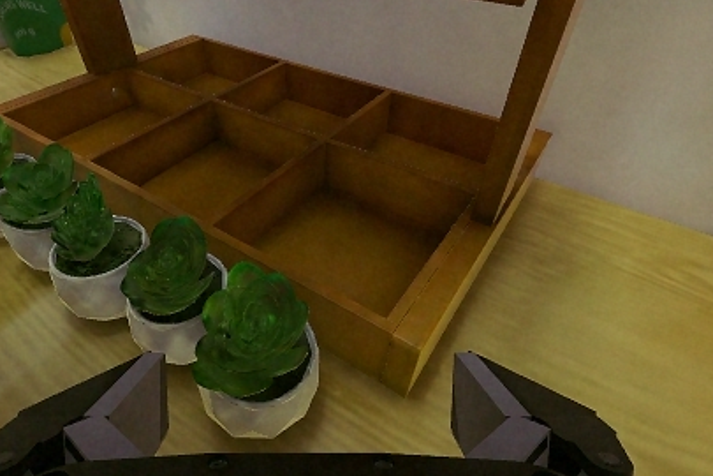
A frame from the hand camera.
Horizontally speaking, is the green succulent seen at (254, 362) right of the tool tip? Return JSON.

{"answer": false}

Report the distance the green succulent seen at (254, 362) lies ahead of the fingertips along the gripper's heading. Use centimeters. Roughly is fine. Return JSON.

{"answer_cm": 4}

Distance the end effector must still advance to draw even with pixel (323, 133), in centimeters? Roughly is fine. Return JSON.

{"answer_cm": 31}

